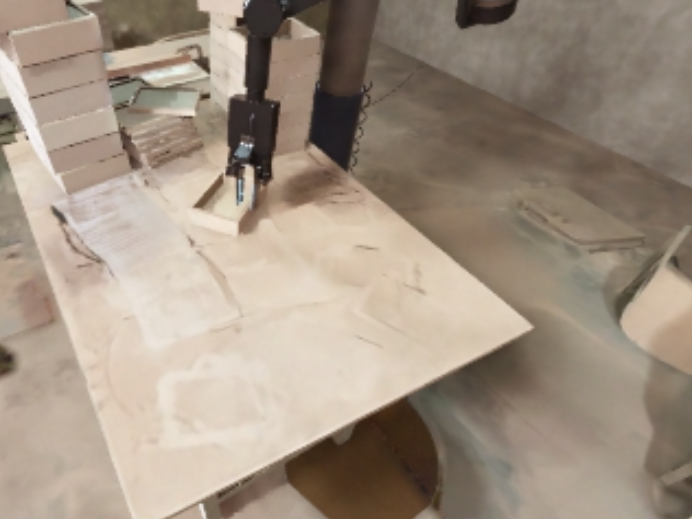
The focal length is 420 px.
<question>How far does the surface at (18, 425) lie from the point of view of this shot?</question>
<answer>The distance between the camera and the surface at (18, 425) comes out to 1163 mm.</answer>
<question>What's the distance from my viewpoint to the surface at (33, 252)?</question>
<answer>Seen from the camera, the surface at (33, 252) lies at a depth of 1758 mm.</answer>
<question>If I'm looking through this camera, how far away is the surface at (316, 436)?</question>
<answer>The surface at (316, 436) appears at a camera distance of 625 mm.</answer>
